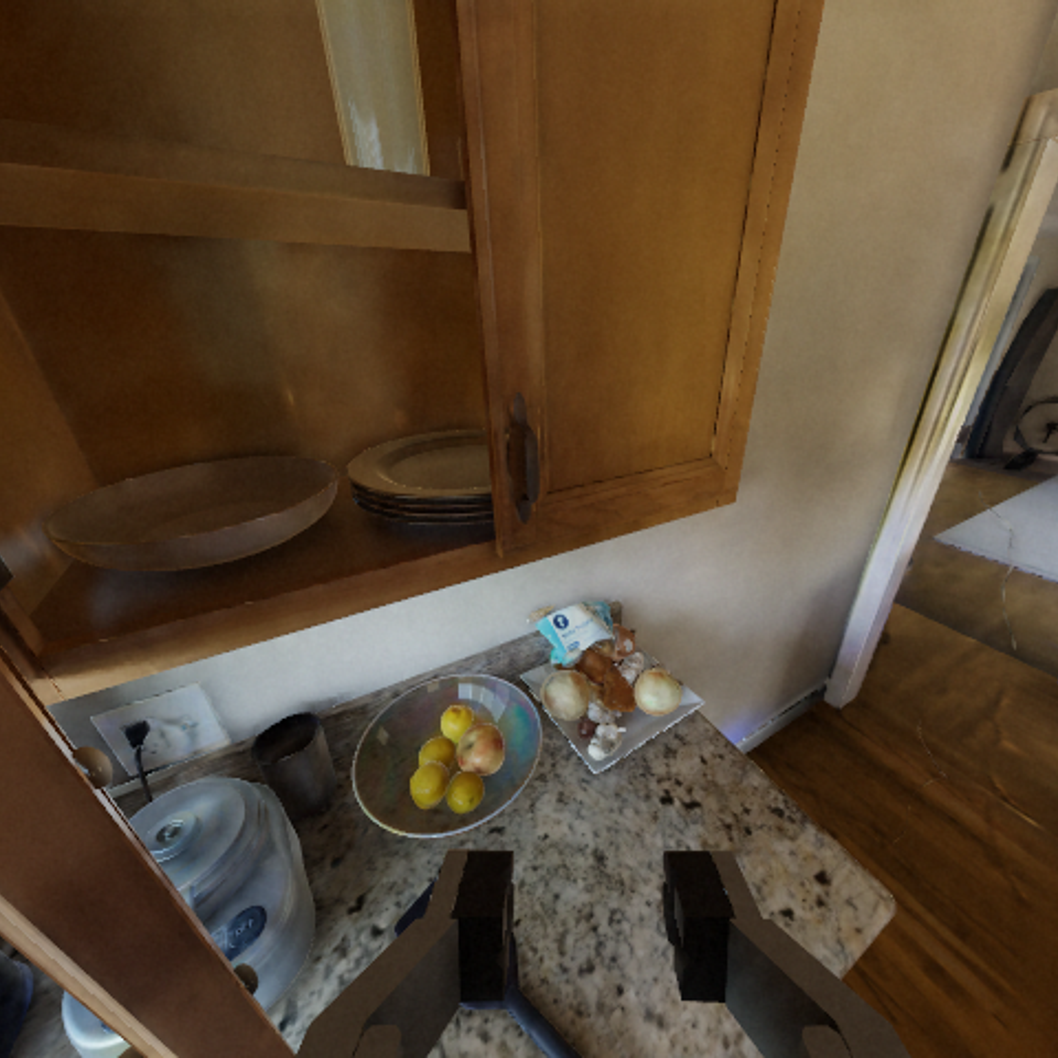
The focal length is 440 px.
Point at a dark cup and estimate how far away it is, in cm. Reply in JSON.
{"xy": [298, 768], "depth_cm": 66.9}
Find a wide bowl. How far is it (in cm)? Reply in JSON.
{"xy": [159, 508], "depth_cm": 50.2}
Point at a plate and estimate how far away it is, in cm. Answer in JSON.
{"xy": [455, 463], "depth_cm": 57.8}
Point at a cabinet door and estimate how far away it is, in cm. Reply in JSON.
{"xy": [622, 366], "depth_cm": 44.9}
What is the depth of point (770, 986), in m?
0.07
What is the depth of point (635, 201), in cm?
39.1
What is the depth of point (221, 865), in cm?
50.8
